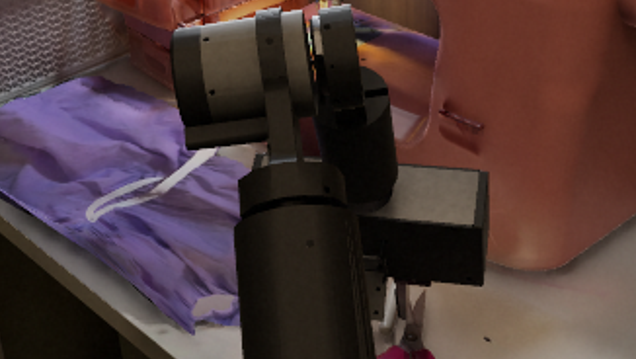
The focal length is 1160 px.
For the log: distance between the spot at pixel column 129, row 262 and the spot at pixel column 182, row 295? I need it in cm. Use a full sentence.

The distance from the spot at pixel column 129, row 262 to the spot at pixel column 182, row 295 is 5.9 cm.

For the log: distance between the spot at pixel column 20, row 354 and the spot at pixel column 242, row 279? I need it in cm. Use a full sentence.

The distance from the spot at pixel column 20, row 354 to the spot at pixel column 242, row 279 is 135.9 cm.

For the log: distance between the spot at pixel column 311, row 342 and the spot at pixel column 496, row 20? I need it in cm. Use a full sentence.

The distance from the spot at pixel column 311, row 342 to the spot at pixel column 496, row 20 is 41.1 cm.

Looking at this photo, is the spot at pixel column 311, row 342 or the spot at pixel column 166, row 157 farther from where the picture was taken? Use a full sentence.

Of the two, the spot at pixel column 311, row 342 and the spot at pixel column 166, row 157, the farther is the spot at pixel column 166, row 157.

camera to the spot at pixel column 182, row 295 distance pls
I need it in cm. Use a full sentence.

The distance from the camera to the spot at pixel column 182, row 295 is 94.1 cm.

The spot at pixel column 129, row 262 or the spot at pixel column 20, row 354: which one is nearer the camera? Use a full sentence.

Comparing how far the spot at pixel column 129, row 262 and the spot at pixel column 20, row 354 are from the camera, the nearer is the spot at pixel column 129, row 262.

